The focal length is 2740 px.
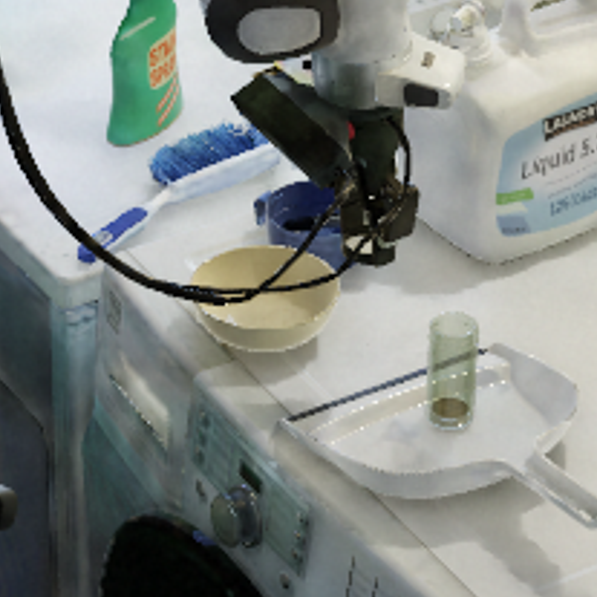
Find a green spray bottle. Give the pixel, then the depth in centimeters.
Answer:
[145,85], 304.4 centimeters

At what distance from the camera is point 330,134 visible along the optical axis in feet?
7.590

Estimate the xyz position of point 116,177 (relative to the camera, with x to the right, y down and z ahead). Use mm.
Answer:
(-200, -133, 3011)

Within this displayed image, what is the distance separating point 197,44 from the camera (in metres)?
3.267

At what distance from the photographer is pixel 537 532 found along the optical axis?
2.374m

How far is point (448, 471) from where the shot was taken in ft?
7.732

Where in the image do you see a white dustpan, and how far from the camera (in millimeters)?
[370, 434], 2479 millimeters

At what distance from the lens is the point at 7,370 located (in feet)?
9.943

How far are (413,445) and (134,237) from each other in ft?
1.815

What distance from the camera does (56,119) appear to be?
3.118 m

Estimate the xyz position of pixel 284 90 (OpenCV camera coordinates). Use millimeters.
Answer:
(-13, -180, 2370)

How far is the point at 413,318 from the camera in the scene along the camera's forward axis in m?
2.641

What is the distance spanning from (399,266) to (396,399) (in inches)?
9.36

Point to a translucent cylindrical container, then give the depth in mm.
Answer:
(457, 382), 2456 mm

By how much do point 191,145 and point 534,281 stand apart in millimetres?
482

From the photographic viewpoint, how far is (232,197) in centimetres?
297.2
